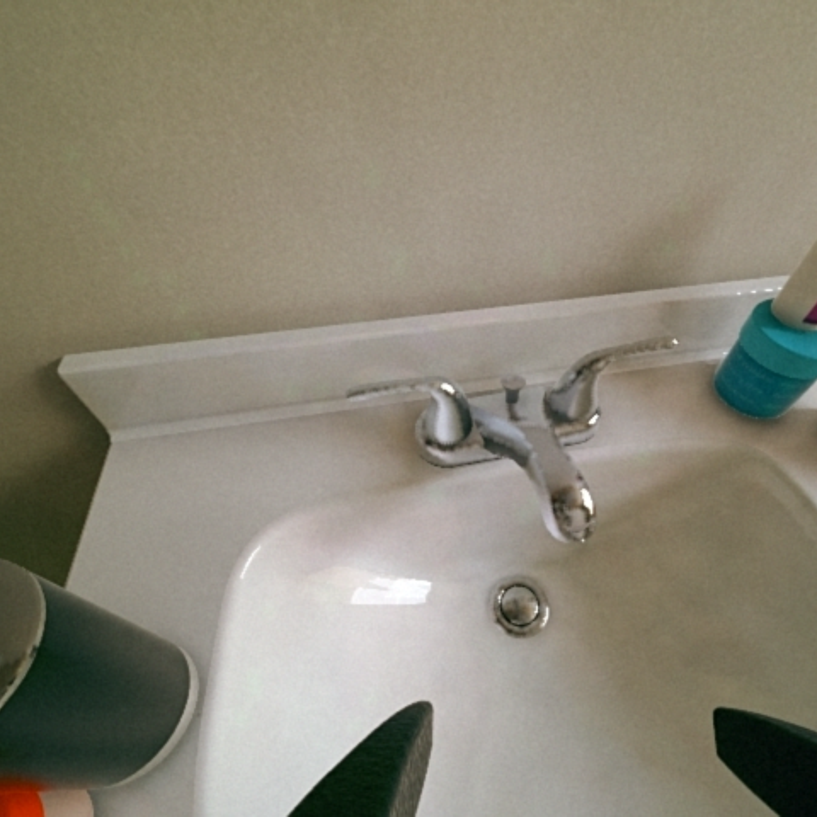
Query: Please say if the teal blue container seen at <744, 375> is on the left or right of the tool.
(1) right (2) left
Result: (1)
Query: fingertips to the soap dispenser seen at <46, 659>, forward component along the gripper's pointing direction only?
(1) 0.5 inches (2) 0.3 inches (3) 1.0 inches
Result: (3)
Query: Which way, and how far, should the hand shift sideways to be centered on the soap dispenser seen at <46, 659>?
(1) left 6.7 inches (2) right 6.7 inches
Result: (1)
